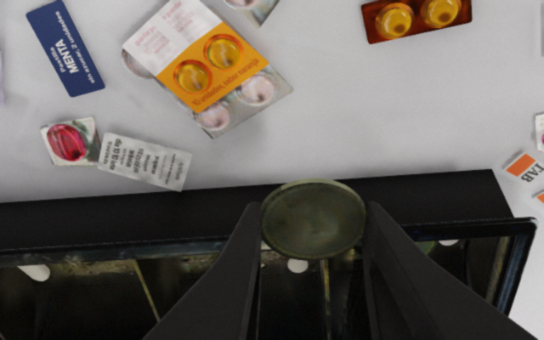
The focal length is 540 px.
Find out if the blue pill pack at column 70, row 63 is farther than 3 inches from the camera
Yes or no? Yes
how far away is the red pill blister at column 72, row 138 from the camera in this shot 7.5 inches
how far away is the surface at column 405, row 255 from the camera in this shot 4.5 inches
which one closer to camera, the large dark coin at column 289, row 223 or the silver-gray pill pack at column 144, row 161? The large dark coin
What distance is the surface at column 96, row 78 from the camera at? 7.0 inches
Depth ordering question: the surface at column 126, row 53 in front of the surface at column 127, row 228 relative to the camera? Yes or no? Yes
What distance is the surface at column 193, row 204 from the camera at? 8.1 inches
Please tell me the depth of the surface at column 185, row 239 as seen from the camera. 7.3 inches
